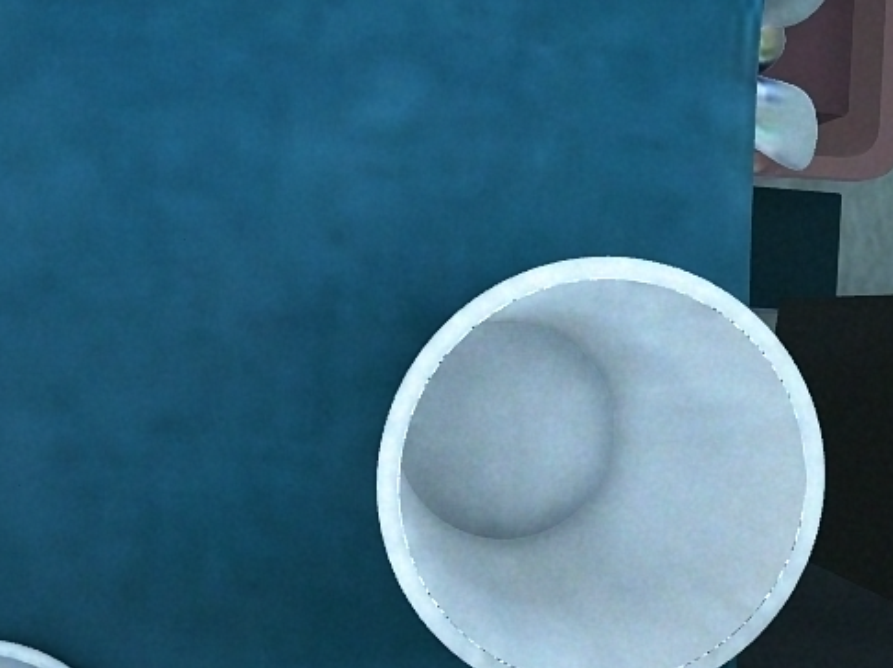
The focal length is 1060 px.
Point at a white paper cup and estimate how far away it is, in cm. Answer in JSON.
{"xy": [647, 468], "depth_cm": 23.2}
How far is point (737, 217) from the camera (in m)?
0.255
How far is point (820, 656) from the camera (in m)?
0.848
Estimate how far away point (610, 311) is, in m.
0.204
